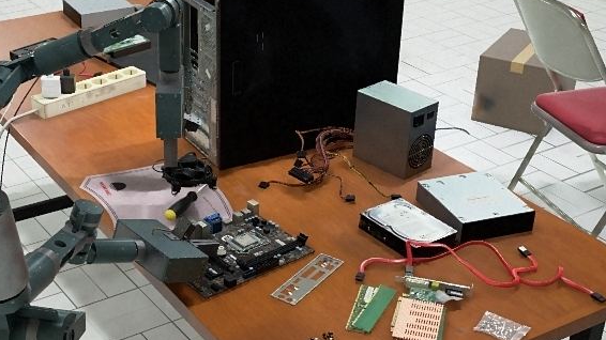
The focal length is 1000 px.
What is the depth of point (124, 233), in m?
1.648
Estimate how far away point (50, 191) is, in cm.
352.0
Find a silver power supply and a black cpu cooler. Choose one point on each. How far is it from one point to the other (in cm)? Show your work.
Silver power supply: at (405, 117), depth ≈ 193.8 cm
Black cpu cooler: at (195, 171), depth ≈ 184.0 cm
Offset across the image ≈ 42.1 cm
Depth offset = 193.8 - 184.0 = 9.8 cm
Straight-line distance = √(offset across the image² + depth offset²) = √(42.1² + 9.8²) = 43.2 cm
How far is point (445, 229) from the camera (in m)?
1.762
